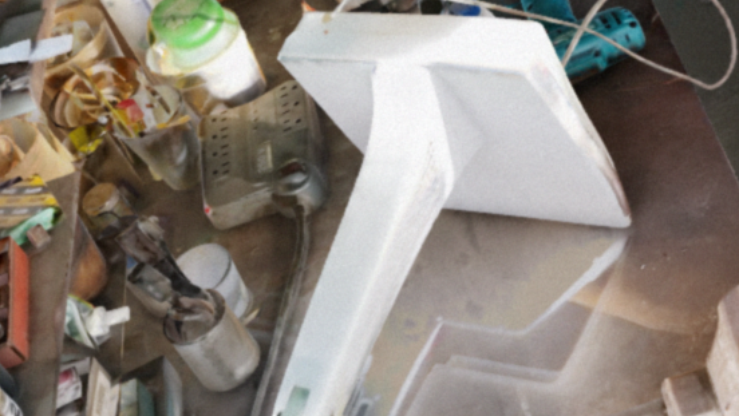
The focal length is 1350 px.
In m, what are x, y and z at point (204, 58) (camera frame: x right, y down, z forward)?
(-0.170, -0.155, 1.384)

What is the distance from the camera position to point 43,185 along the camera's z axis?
43.87 inches

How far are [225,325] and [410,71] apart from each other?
0.295 meters

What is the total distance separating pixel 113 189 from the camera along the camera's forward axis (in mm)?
1341

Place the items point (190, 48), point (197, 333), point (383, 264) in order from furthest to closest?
point (190, 48)
point (197, 333)
point (383, 264)

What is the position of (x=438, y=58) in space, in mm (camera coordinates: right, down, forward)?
(51, -110, 984)

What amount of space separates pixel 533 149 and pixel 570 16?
28.5 centimetres

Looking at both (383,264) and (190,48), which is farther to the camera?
(190,48)

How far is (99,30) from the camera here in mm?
1484

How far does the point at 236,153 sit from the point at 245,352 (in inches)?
10.11

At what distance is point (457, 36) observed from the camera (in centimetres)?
98.9

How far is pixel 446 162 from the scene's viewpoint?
1031 mm

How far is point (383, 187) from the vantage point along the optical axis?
1.005 meters

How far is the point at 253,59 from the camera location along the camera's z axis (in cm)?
144.4

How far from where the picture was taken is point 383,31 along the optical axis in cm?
102.8

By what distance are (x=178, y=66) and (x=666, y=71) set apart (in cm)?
49.9
